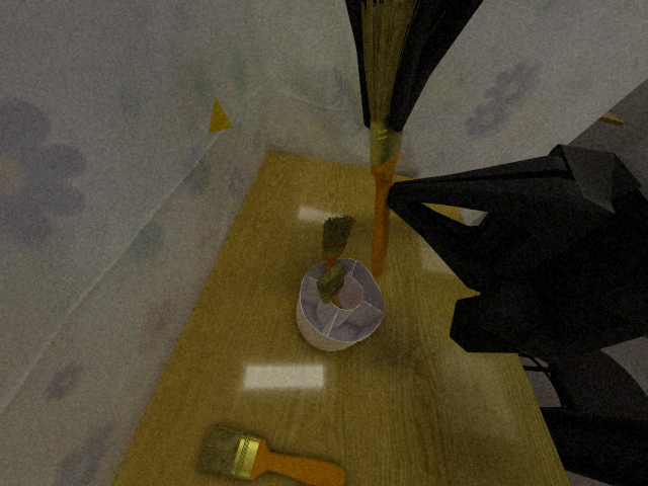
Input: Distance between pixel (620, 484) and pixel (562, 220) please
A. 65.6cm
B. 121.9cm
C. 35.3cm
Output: A. 65.6cm
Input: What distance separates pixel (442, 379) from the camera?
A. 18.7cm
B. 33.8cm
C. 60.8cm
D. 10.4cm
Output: B. 33.8cm
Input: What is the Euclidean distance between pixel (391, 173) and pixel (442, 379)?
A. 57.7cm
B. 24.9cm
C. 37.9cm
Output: C. 37.9cm
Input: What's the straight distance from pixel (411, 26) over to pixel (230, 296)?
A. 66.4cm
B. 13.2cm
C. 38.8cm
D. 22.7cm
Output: C. 38.8cm
